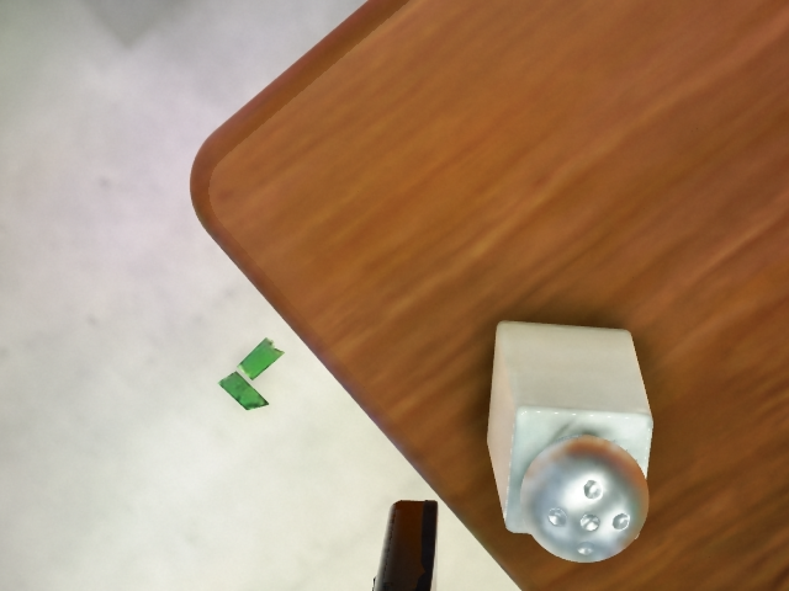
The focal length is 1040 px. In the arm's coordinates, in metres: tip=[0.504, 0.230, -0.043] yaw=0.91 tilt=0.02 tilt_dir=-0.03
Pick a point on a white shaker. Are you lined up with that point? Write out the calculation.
White shaker: at (559, 475)
Where the gripper would land: (610, 450)
Error right in the picture ≈ -0.010 m
Error up in the picture ≈ -0.004 m
Picture right, in the arm's axes = (cos(yaw), sin(yaw)) = (cos(0.91), sin(0.91)) = (0.614, 0.790)
Picture up, in the arm's axes = (-sin(yaw), cos(yaw)) = (-0.790, 0.614)
Move = error right * picture right + error up * picture up = -0.010 * (0.614, 0.790) + (-0.004) * (-0.790, 0.614) = (-0.003, -0.010) m
Target = tip + move = (0.504, 0.230) + (-0.003, -0.010) = (0.501, 0.220) m
Length of the move = sqrt((-0.003)^2 + (-0.010)^2) = 0.010 m
Lined up (within 0.02 m)? 0.010 < 0.02, so yes
